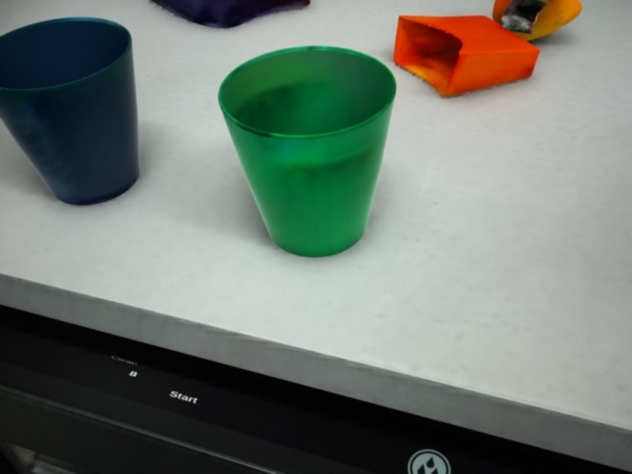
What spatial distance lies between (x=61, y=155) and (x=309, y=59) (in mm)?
135

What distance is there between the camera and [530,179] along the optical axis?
37.4cm

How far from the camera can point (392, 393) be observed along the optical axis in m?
0.296

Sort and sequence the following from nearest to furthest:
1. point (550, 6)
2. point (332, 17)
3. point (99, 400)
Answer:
point (99, 400) → point (550, 6) → point (332, 17)

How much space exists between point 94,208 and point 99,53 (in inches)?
3.43

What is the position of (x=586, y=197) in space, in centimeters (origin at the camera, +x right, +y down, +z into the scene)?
(14.2, -2.1, 36.0)

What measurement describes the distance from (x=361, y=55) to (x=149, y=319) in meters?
0.161

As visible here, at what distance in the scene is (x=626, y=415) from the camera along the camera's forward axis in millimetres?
263

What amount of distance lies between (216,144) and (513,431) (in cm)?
24.0

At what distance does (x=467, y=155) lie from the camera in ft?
1.294

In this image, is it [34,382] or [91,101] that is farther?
[34,382]

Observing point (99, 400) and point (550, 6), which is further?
point (550, 6)

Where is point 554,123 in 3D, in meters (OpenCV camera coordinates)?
(0.144, -0.069, 0.414)

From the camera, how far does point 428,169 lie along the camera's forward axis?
1.270 feet

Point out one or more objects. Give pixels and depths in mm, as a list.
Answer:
- green cup (276, 100): 342 mm
- blue cup (66, 81): 392 mm

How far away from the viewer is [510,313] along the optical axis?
0.998ft

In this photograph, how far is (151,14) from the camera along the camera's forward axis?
1.866 feet

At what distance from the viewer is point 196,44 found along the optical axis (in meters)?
0.522
